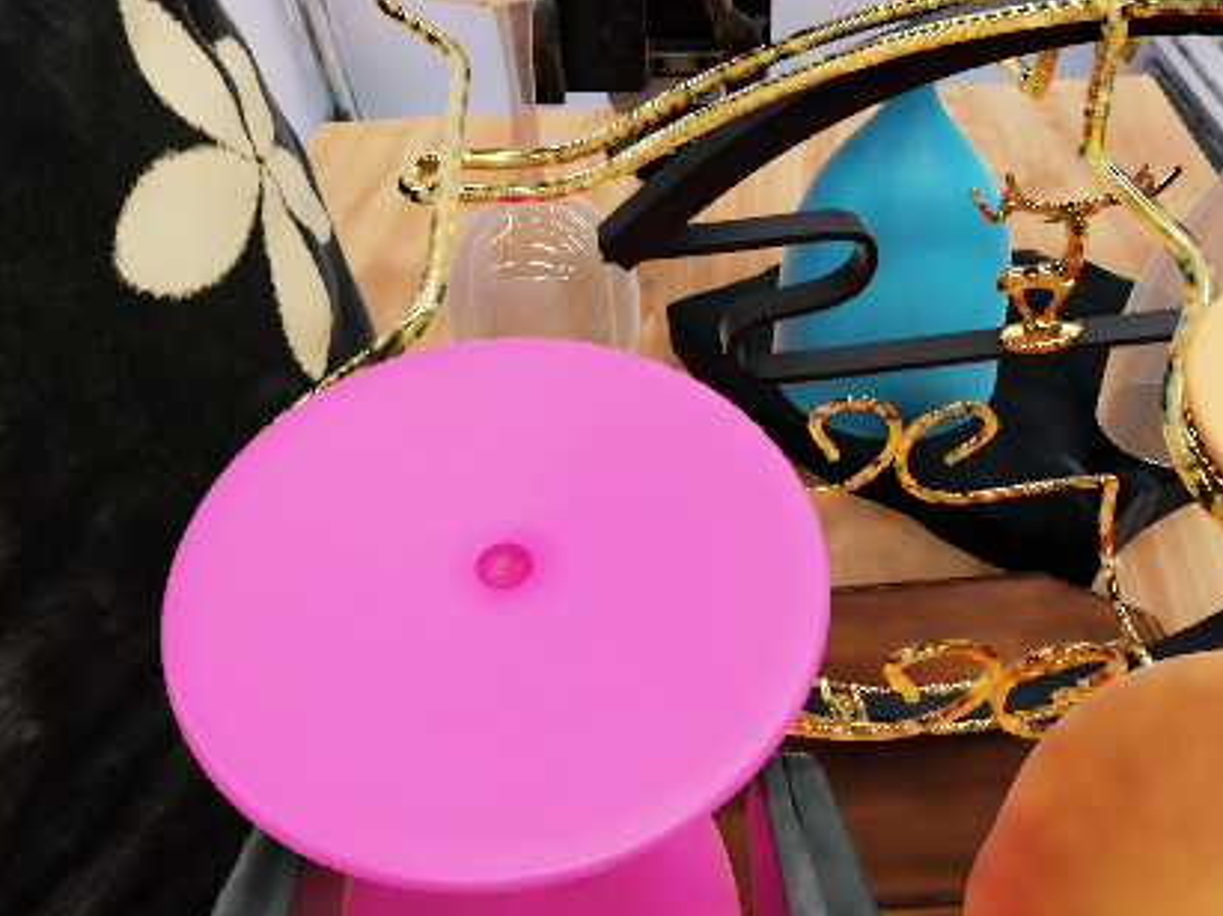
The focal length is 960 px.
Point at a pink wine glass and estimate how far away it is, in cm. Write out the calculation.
Location: (516, 742)
Edges: (161, 643), (823, 643)
Span in pixels = 823 - 161 = 662 px
Real span ≈ 7.0 cm
Distance from the camera = focal length * real span / span in pixels = 960 * 7.0 / 662 = 10.2 cm
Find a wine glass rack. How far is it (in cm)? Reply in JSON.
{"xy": [944, 715], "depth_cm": 26.1}
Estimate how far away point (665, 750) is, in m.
0.093
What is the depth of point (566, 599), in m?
0.110
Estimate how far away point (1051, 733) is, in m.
0.194
